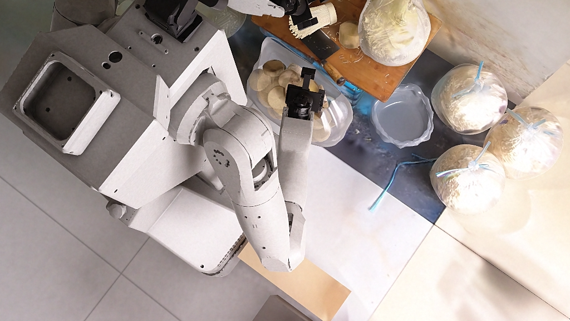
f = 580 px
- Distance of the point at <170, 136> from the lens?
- ~3.9 feet
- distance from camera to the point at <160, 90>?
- ~3.3 feet
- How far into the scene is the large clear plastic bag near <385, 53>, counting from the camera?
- ~6.0 feet
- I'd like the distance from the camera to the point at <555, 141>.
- ~6.4 feet
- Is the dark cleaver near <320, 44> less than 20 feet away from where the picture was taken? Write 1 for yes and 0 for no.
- 1
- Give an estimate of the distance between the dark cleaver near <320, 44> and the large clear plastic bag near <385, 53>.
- ~0.8 feet
